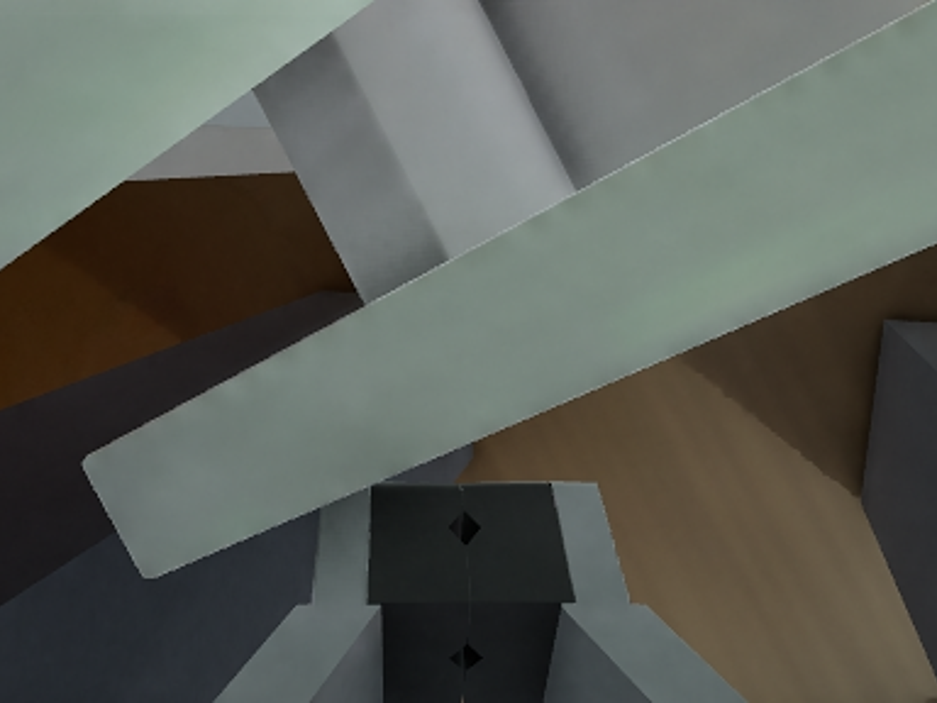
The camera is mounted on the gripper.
so is the spot at (108,677) left of the tool tip or what
Yes

What forward distance along the gripper's pointing direction separates the fingertips from the spot at (108,677)? In metres, please.
0.089 m

